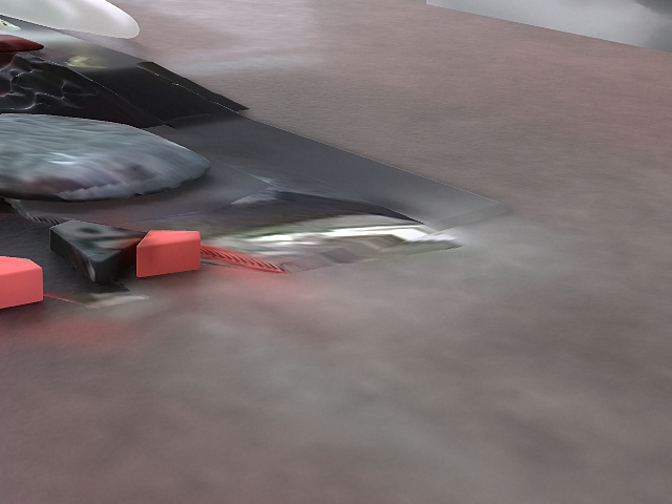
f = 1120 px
Which is the more faraway one, the spot at pixel column 213, row 143 or the red block at column 151, row 251?
=> spot at pixel column 213, row 143
whether the dark angular block at column 76, row 240 is farther from the viewer than the spot at pixel column 134, row 484
=> yes
Estimate the distance that separates the red block at column 151, row 251 and the dark angular block at column 76, row 240. Answer in centimeters. Round it.
=> 4
Is the spot at pixel column 142, row 125 located more distant from the camera compared to the spot at pixel column 153, row 313?
=> yes
The spot at pixel column 14, row 350 is less than 100 centimetres from camera, true?
=> yes
